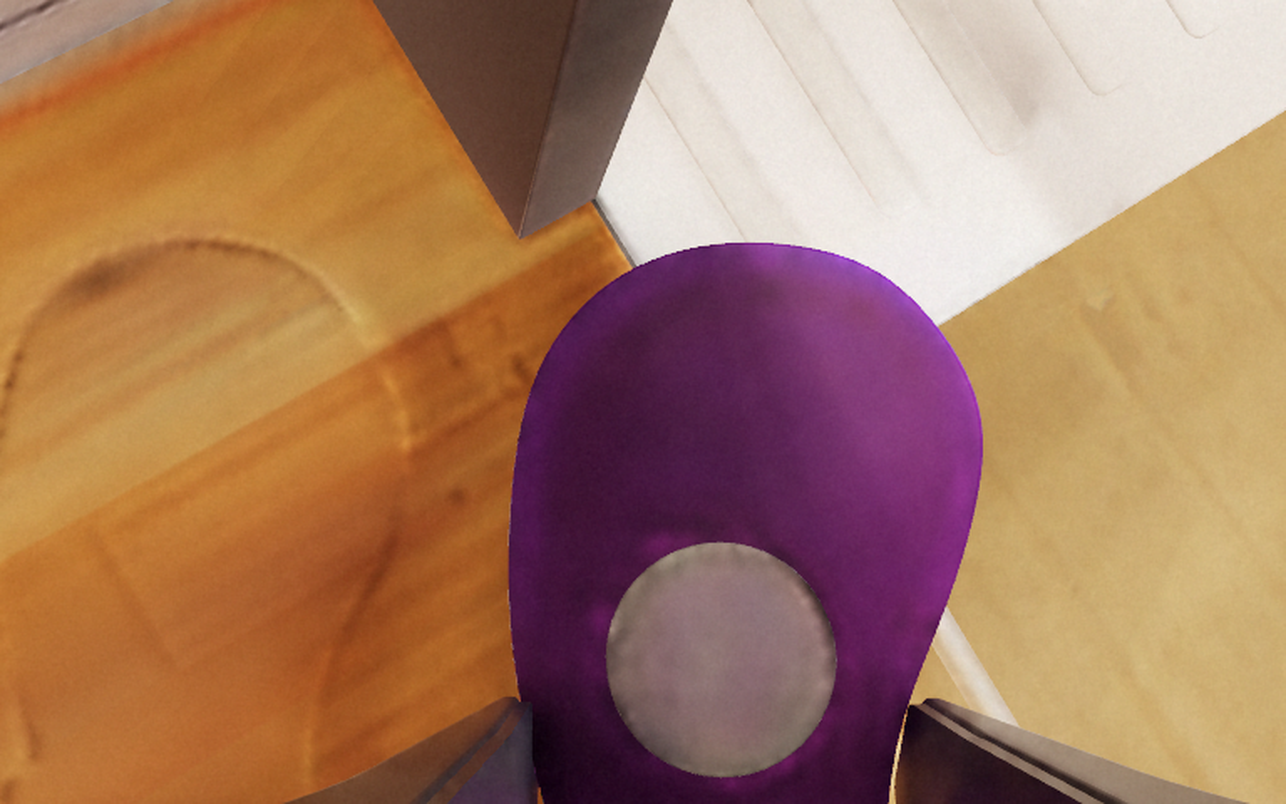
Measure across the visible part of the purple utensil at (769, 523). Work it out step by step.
Physical size ≈ 3.9 cm
Opposite edges: (509, 523), (970, 523)
Apparent size = 970 - 509 = 461 px
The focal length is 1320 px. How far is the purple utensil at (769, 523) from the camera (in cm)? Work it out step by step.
Depth = focal length · physical size / apparent size = 1320 · 3.9 / 461 = 11.2 cm
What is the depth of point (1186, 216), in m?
0.30
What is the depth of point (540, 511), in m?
0.11
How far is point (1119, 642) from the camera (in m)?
0.28
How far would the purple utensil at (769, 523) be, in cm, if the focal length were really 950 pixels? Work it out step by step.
Depth = focal length · physical size / apparent size = 950 · 3.9 / 461 = 8.0 cm
